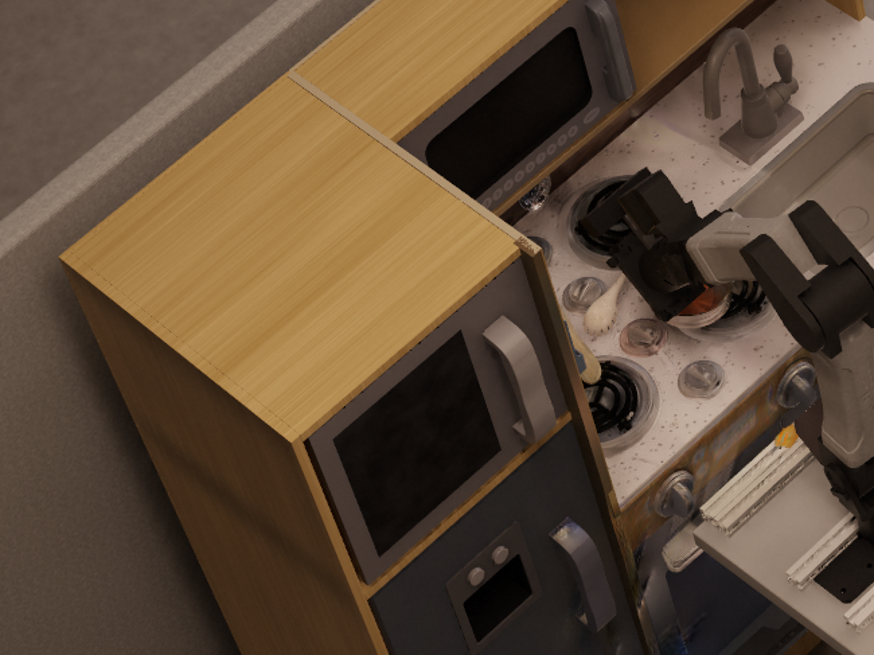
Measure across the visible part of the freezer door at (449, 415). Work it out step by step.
Actual size ≈ 28.6 cm
Endpoints: (336, 513), (544, 335)
Size in pixels = sqrt((544 - 336)^2 + (513 - 335)^2) = 274 px
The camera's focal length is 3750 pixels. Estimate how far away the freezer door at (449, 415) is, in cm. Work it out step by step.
Distance from the camera = focal length * actual size / size in pixels = 3750 * 28.6 / 274 = 391.4 cm
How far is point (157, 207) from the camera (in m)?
3.843
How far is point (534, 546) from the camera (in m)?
4.020
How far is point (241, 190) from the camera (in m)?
3.840
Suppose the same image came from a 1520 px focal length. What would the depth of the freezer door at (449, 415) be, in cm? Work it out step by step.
Distance from the camera = focal length * actual size / size in pixels = 1520 * 28.6 / 274 = 158.7 cm
